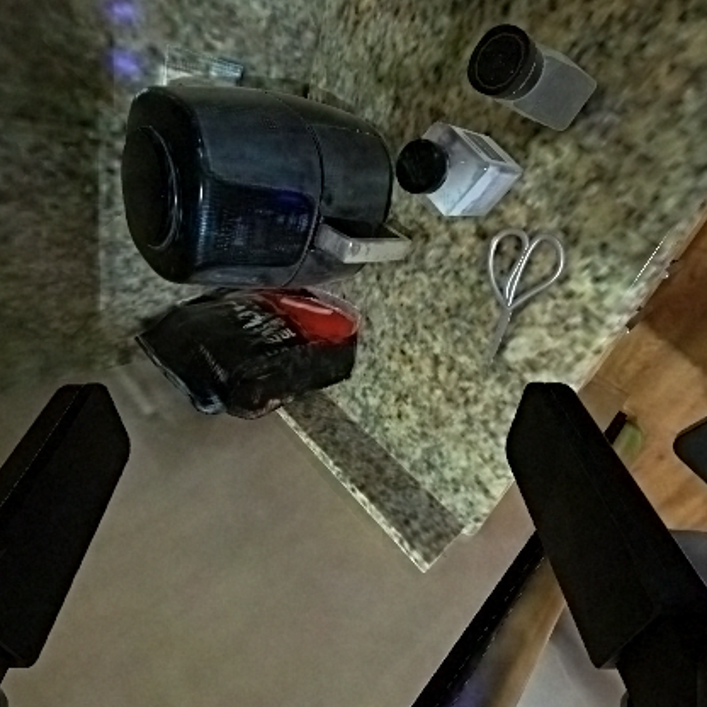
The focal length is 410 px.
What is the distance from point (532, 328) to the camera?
1.769 feet

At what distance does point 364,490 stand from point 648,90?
62.3cm

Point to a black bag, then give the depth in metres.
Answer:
(228, 339), 0.651 metres

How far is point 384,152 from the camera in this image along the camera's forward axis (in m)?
0.575

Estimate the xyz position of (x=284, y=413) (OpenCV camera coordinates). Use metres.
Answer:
(-0.134, 0.109, 0.774)

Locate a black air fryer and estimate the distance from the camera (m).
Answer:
(277, 186), 0.454 m

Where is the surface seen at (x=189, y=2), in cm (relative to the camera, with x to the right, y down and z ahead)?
(-22.3, -47.5, 49.3)

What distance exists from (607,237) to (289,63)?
560mm

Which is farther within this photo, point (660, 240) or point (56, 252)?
point (56, 252)

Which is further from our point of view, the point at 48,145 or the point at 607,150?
the point at 48,145

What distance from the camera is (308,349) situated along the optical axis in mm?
701

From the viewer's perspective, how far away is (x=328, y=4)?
0.616 m

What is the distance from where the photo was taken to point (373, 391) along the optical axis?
758 millimetres

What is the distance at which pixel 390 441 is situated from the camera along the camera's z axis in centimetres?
75.9

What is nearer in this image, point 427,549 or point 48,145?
point 48,145

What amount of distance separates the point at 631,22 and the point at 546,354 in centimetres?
36.0

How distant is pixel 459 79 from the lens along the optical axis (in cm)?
51.5

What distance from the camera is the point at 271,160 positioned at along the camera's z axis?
1.449ft

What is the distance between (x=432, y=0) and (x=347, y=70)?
16.3 cm
